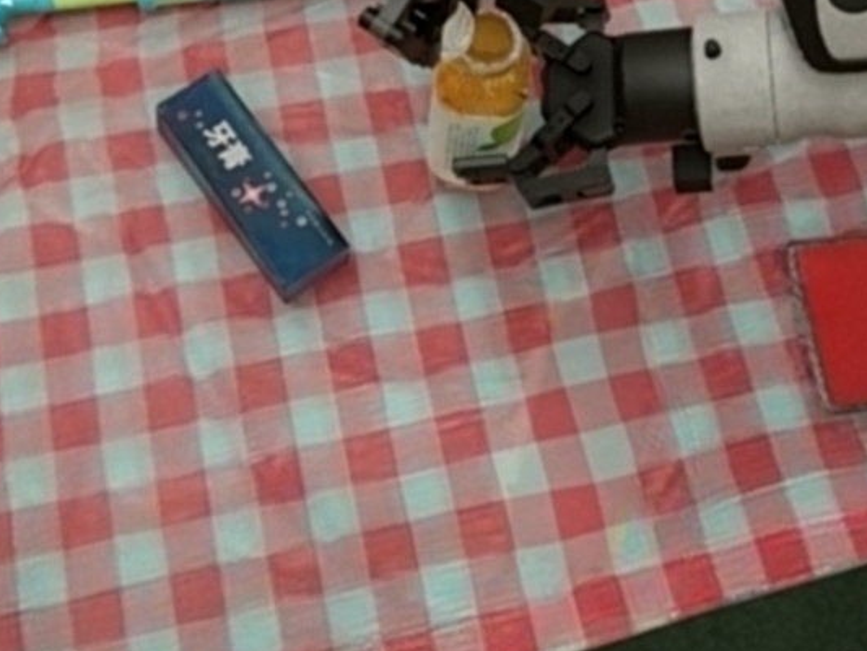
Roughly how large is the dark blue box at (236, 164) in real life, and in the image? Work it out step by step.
True span ≈ 16.6 cm
Endpoints: (181, 89), (322, 281)
Span in the image = √((322 − 181)² + (281 − 89)²) = 238 px
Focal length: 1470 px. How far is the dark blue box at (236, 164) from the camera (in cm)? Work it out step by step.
Depth = focal length × true span ÷ span in the image = 1470 × 16.6 ÷ 238 = 102.5 cm
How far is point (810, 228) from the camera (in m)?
1.047
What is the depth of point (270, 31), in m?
1.079
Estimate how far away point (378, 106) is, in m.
1.061
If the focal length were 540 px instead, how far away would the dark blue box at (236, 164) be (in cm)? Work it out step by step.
Depth = focal length × true span ÷ span in the image = 540 × 16.6 ÷ 238 = 37.7 cm
